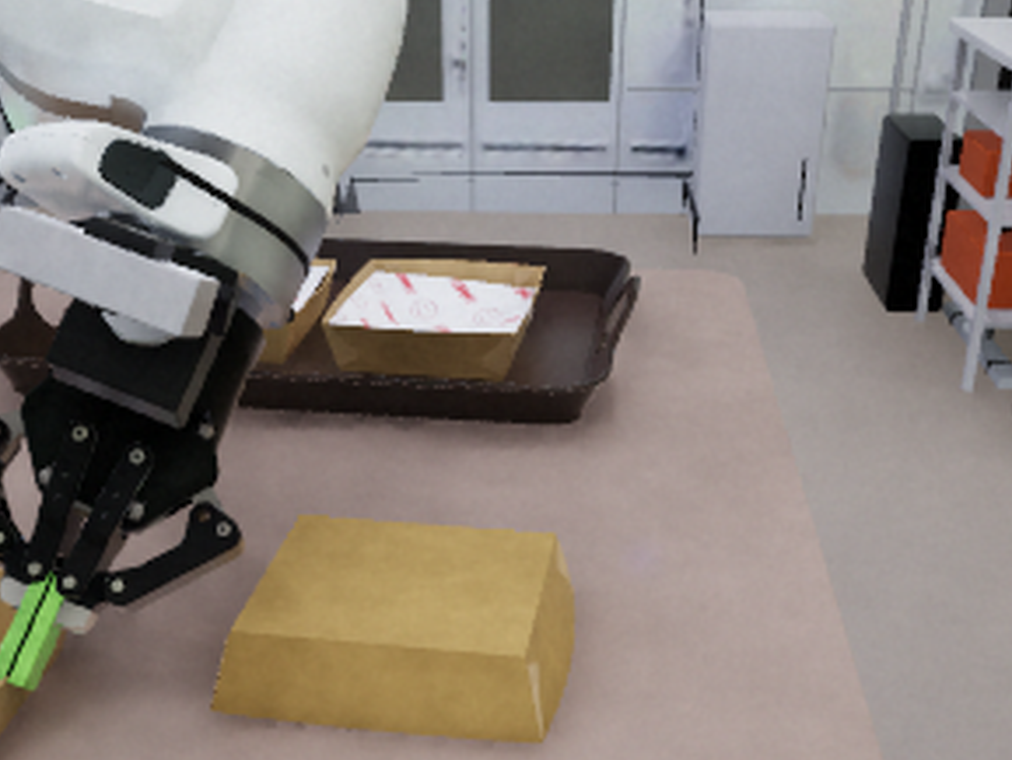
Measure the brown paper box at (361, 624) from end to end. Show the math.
True size ≈ 14.8 cm
Endpoints: (238, 615), (573, 641)
Size in the image = √((573 - 238)² + (641 - 615)²) = 336 px
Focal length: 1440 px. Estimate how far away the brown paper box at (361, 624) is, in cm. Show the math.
Depth = focal length · true size / size in the image = 1440 · 14.8 / 336 = 63.4 cm
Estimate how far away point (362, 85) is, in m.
0.610
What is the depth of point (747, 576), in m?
0.707
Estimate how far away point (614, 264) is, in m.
1.068
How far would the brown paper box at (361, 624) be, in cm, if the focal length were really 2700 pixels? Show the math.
Depth = focal length · true size / size in the image = 2700 · 14.8 / 336 = 118.9 cm
